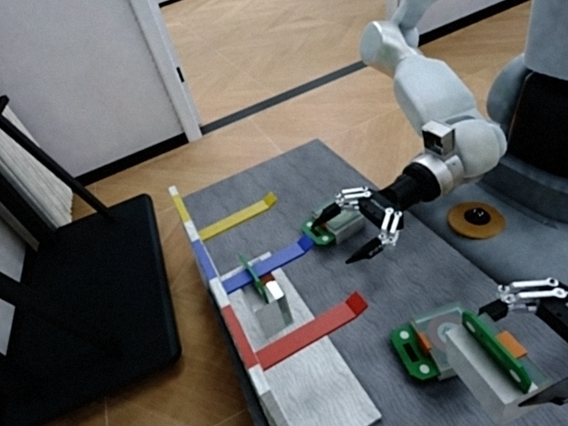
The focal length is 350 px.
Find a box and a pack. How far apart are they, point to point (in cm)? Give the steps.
Box: pixel (274, 312), depth ≈ 47.6 cm
Pack: pixel (490, 360), depth ≈ 34.2 cm
Difference across the image ≈ 20.2 cm
Depth difference = 47.6 - 34.2 = 13.4 cm
Total distance = √(difference across the image² + depth difference²) = √(20.2² + 13.4²) = 24.2 cm
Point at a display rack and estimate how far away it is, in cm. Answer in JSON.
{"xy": [307, 386], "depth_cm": 51.5}
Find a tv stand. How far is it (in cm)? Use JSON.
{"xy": [125, 314], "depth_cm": 92.9}
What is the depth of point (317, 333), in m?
0.386
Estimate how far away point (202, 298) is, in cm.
101.8
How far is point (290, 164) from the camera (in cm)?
94.2
